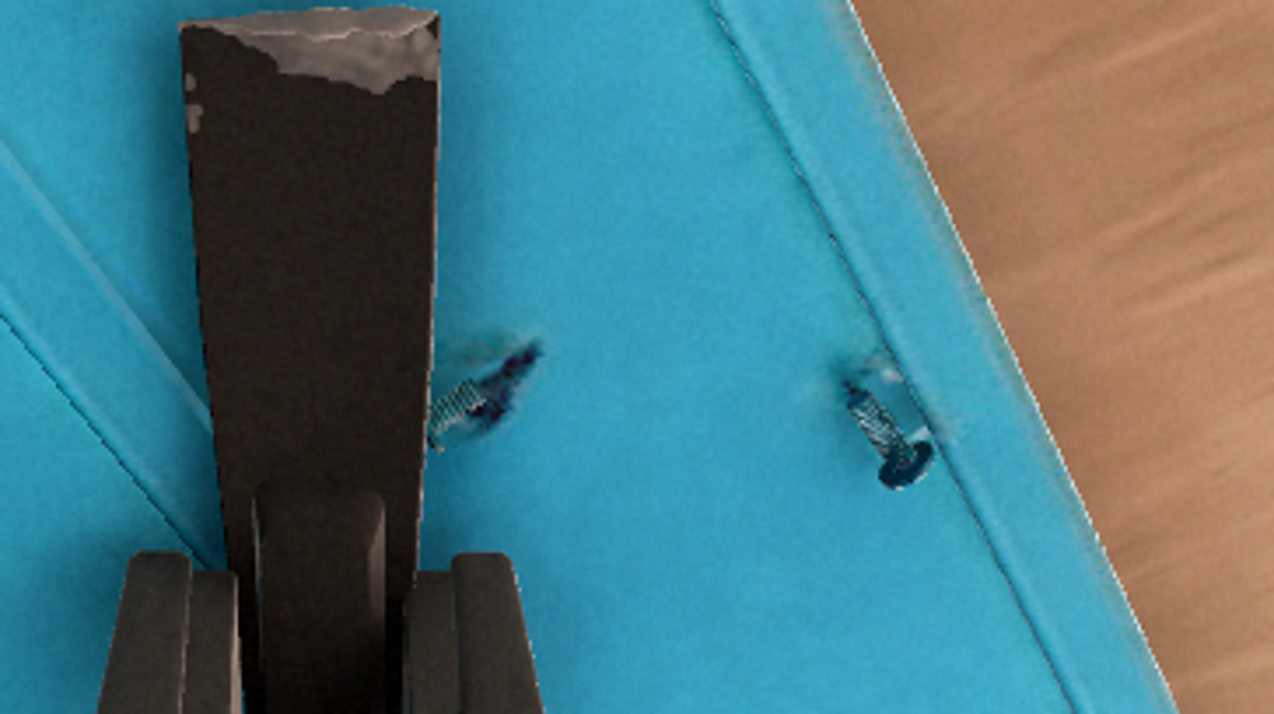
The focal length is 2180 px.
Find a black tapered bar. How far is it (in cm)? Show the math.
Position in the image: (337, 425)
Endpoints: (210, 414), (426, 414)
Span in pixels = 426 - 210 = 216 px
Physical span ≈ 1.4 cm
Depth = focal length * physical span / span in pixels = 2180 * 1.4 / 216 = 14.1 cm
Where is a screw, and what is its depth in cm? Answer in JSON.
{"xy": [897, 456], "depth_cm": 14.6}
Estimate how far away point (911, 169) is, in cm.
13.4
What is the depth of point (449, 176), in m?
0.136
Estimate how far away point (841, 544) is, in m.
0.155
